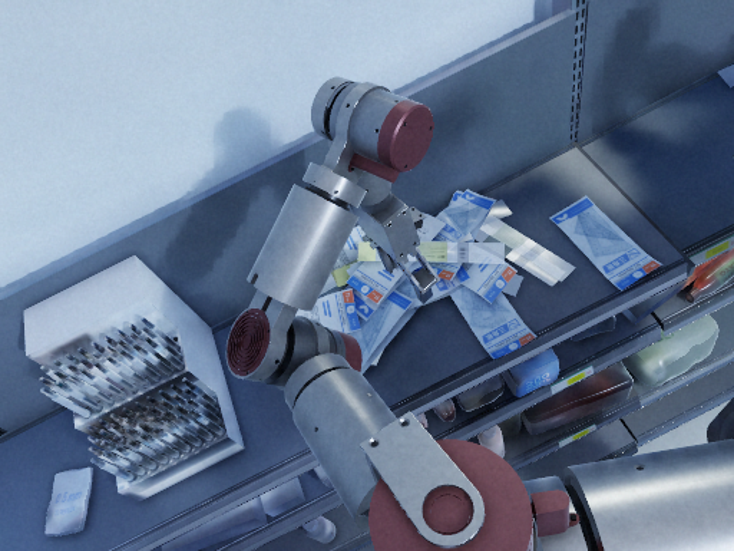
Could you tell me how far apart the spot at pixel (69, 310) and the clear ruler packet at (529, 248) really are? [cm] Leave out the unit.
73.5

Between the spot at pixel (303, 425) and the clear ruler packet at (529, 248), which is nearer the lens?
spot at pixel (303, 425)

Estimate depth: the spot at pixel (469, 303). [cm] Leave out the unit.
97.4

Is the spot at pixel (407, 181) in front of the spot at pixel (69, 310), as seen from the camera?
No

